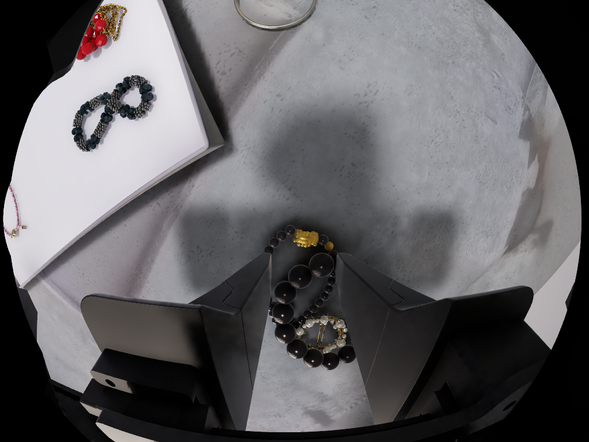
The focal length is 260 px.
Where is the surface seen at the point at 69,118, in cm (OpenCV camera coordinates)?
(-16.3, -7.4, 13.0)

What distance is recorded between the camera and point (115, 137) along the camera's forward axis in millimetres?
138

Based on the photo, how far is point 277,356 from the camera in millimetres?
198

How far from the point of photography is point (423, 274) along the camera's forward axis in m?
0.179

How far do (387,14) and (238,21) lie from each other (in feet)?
0.308

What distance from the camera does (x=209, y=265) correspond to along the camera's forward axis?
171 millimetres

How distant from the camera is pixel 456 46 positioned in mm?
127

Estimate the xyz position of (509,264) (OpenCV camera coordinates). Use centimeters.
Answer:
(23.5, 4.7, 21.7)

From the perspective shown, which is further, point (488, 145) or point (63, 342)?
point (63, 342)

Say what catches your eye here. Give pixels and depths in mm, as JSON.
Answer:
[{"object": "silver hoop", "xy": [242, 16], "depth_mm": 121}, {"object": "small black bead bracelet", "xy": [301, 240], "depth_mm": 157}, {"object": "dark bead bracelet", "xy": [107, 99], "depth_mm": 121}, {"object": "round white pearl hair clip", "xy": [341, 329], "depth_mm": 182}, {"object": "large black bead bracelet", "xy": [300, 272], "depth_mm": 159}, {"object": "gold chain", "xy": [104, 24], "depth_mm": 102}]

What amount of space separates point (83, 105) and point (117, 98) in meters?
0.031

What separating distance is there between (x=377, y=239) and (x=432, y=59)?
12.7 cm

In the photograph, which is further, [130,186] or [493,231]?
[493,231]

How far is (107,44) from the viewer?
116mm

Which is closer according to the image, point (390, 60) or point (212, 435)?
point (212, 435)

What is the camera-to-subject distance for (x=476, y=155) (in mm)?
151

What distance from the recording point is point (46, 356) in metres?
0.205

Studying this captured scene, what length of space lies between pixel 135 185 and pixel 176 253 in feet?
0.179
